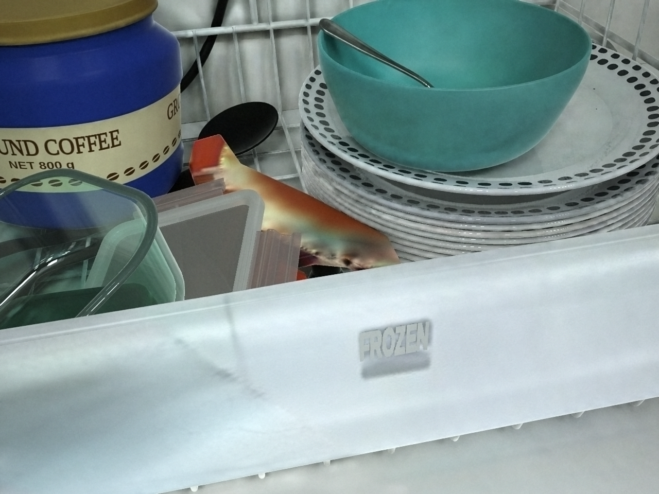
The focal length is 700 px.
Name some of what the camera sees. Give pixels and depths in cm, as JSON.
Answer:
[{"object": "silver spoon", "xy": [331, 29], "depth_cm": 46.1}]

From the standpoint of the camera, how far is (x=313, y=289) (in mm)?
277

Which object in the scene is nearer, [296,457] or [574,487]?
[296,457]

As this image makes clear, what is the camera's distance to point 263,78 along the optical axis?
68.4 centimetres

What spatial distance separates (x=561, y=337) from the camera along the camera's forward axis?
12.51 inches

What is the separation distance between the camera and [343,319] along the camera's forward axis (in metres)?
0.284

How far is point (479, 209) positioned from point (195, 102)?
353 millimetres

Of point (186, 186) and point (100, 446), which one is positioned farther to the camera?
point (186, 186)

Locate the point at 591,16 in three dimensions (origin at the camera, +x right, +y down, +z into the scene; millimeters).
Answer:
(266, -234, 714)

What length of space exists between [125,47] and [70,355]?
28.3cm

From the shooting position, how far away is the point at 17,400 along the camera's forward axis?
0.276 meters

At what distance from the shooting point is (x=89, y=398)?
283 millimetres

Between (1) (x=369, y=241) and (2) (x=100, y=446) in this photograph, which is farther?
(1) (x=369, y=241)

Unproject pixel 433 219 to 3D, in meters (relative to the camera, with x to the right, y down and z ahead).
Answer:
(0.064, -0.017, 0.429)

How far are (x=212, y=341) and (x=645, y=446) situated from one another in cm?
24.4

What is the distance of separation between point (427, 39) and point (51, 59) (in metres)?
0.266

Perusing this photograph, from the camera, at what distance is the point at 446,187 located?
41.1 centimetres

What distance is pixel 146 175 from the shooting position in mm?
527
